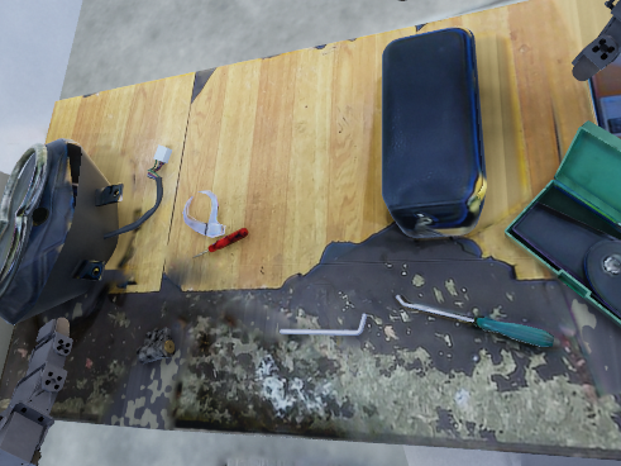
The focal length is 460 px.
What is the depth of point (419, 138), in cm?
44.9
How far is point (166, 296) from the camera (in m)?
0.551
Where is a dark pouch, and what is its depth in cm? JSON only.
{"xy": [423, 131], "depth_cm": 45.1}
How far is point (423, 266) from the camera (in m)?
0.461
